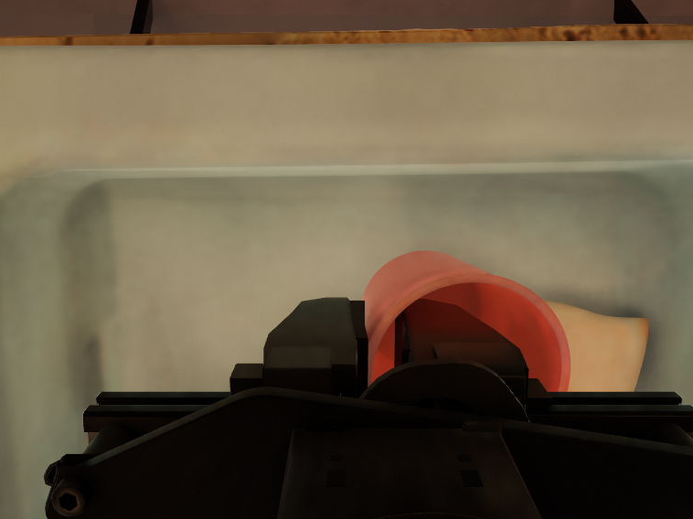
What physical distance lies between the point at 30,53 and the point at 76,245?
0.077 meters

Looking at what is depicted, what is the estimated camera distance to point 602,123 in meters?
0.181

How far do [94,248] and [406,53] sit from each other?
117mm

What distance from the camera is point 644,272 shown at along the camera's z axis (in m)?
0.246

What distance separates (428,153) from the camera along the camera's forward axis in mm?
178

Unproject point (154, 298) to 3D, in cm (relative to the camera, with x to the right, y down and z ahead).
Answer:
(-6.1, 1.2, 23.5)

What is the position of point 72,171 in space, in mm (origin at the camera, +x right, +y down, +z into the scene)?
(-66, -21, 180)

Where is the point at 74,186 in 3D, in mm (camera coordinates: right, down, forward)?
(-77, -21, 211)

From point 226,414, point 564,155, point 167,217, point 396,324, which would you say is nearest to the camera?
point 226,414

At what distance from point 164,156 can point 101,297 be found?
79mm

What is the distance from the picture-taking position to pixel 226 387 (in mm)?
243

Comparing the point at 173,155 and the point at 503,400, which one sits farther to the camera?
the point at 173,155

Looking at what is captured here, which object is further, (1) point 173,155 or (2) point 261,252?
(2) point 261,252

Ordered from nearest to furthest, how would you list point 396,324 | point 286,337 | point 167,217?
point 286,337 < point 396,324 < point 167,217

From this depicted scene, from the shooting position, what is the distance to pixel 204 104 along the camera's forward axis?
0.559ft

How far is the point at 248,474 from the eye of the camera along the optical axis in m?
0.104

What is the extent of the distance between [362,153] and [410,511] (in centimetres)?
10.9

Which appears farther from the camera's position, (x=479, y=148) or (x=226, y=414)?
(x=479, y=148)

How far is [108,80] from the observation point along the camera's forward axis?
0.167 m

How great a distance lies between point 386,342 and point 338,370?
7.7cm

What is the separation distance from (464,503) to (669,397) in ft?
0.204

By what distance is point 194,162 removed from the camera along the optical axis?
174 mm

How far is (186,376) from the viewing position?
0.791ft
